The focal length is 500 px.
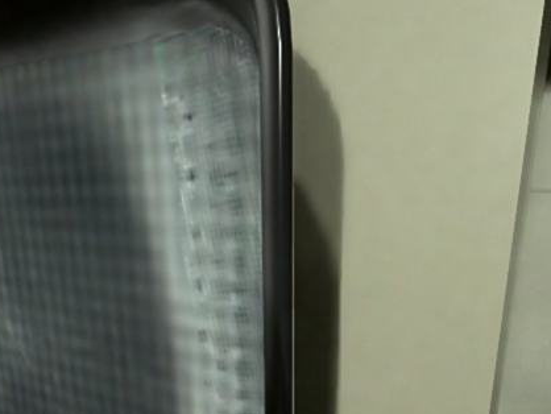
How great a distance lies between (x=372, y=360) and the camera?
11.2cm

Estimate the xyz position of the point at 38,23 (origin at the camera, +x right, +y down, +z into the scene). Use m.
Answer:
(-0.050, -0.037, 0.118)

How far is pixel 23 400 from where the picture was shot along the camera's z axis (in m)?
0.146

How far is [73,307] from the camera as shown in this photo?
0.128 meters

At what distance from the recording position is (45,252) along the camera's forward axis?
13.3 centimetres

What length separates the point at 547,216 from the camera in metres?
0.427

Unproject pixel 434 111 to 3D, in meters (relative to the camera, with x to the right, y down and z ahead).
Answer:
(0.033, -0.018, 0.106)

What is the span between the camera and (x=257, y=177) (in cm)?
9.3

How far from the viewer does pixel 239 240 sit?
0.316 ft

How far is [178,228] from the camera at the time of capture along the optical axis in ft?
0.345

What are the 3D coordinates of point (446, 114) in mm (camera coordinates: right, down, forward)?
(35, -17, 105)

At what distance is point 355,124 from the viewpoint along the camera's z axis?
11.5 centimetres
